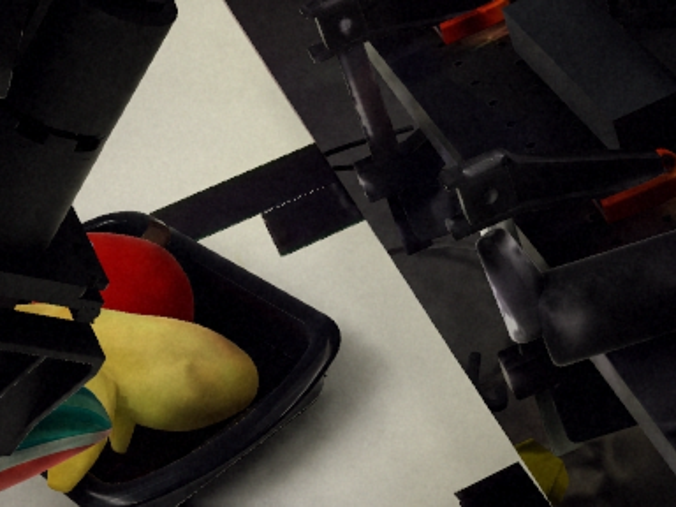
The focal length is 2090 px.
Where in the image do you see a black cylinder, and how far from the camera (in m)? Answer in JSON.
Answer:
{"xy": [585, 314], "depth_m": 0.848}

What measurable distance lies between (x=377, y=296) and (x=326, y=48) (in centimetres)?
13.2

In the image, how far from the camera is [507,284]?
0.852 metres

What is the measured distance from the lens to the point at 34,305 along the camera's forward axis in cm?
101.6

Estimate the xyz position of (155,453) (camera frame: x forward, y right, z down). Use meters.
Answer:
(1.028, -0.089, 0.098)

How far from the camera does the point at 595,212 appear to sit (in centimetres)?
93.5

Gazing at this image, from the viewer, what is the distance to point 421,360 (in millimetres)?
1024

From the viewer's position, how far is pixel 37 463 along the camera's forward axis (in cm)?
82.2

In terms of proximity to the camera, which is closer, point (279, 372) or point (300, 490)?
point (300, 490)

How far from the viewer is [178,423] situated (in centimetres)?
100.0

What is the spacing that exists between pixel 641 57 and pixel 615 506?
3.670 feet

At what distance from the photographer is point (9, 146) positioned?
2.356 feet

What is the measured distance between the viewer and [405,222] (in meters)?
1.156

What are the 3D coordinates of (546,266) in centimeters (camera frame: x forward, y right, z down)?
(92.1, 9.2, 0.6)

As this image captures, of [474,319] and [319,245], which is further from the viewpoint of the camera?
[474,319]

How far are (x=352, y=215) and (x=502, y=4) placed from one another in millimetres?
145

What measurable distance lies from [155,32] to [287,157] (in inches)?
20.23
